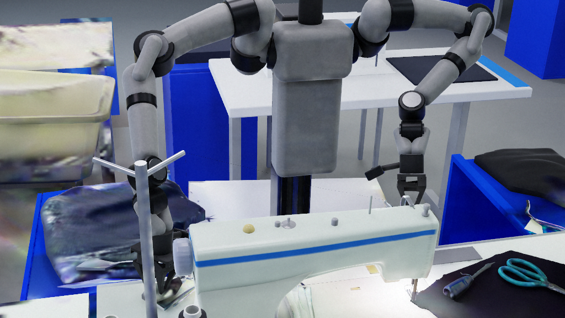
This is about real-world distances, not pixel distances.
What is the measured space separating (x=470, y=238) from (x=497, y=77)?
0.750 meters

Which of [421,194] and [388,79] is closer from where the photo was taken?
[421,194]

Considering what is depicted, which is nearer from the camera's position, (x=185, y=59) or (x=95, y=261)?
(x=95, y=261)

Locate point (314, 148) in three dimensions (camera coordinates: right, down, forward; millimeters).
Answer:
(85, -27, 1813)

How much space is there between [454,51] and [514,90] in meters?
1.092

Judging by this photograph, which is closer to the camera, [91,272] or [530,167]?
[91,272]

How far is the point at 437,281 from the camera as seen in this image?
155.9cm

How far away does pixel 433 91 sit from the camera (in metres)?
1.656

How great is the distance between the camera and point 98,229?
5.711ft

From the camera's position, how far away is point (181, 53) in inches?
60.05

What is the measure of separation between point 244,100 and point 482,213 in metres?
0.925

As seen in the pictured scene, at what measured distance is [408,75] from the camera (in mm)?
2763

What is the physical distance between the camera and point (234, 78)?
8.832ft

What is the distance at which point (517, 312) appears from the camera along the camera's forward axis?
146.9cm

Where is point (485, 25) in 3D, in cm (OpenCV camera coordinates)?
(49.5, -32.7, 168.0)

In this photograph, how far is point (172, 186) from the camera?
1.906 meters

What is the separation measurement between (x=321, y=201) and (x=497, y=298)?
96.1 centimetres
